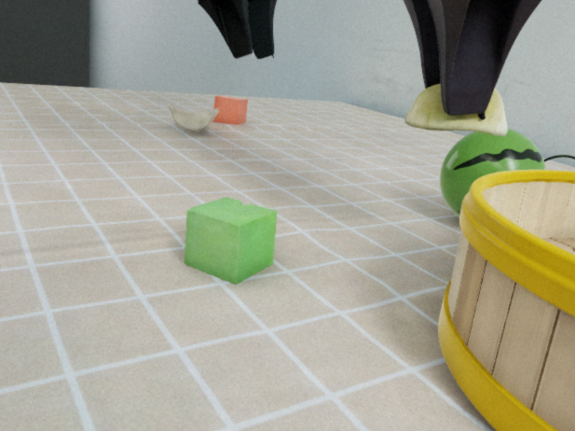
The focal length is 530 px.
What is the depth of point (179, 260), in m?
0.283
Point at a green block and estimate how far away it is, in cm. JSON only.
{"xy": [243, 247], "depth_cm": 26.2}
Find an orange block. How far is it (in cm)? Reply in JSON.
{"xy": [229, 112], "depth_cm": 70.3}
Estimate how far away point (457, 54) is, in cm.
26.0
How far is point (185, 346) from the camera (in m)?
0.207
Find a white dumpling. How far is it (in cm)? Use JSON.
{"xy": [194, 125], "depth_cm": 61.6}
